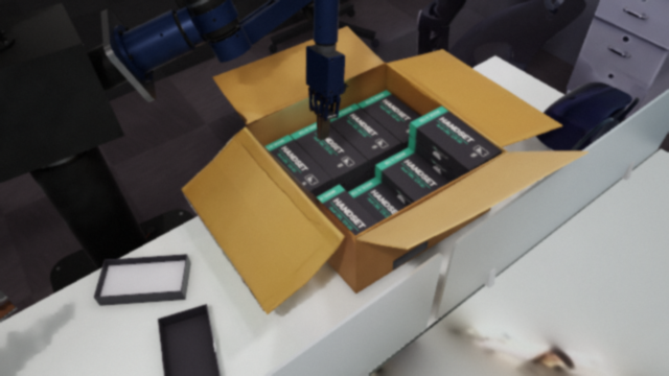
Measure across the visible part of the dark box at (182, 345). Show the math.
Actual size ~ 11.6 cm
Edge pixels: (161, 350), (215, 339)
Size in the image = sqrt((215 - 161)**2 + (350 - 339)**2) = 55 px
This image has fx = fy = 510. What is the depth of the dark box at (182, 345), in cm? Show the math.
Distance = focal length * actual size / size in the image = 510 * 11.6 / 55 = 107.6 cm
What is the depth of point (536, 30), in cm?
234.8
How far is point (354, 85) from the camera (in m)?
1.382
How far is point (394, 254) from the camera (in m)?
1.146
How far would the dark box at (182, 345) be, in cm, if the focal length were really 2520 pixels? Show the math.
Distance = focal length * actual size / size in the image = 2520 * 11.6 / 55 = 531.5 cm
